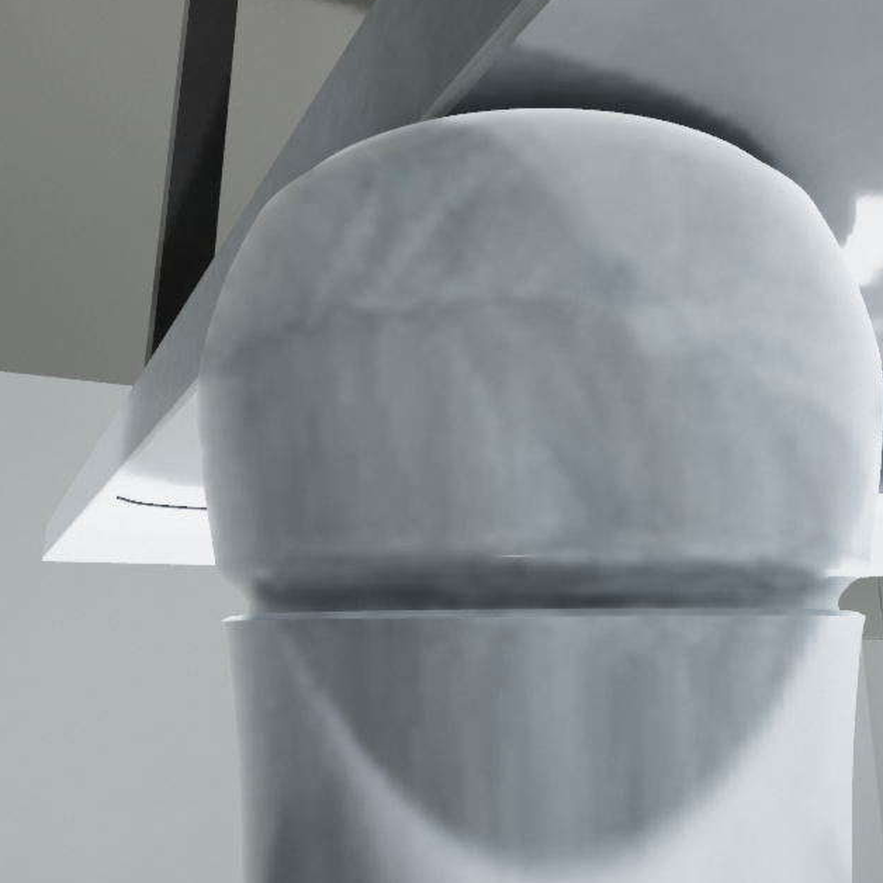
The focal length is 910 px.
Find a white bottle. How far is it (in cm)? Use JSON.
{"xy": [640, 490], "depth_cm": 6.1}
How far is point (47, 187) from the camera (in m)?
1.733
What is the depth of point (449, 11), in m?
0.077
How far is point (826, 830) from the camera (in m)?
0.067
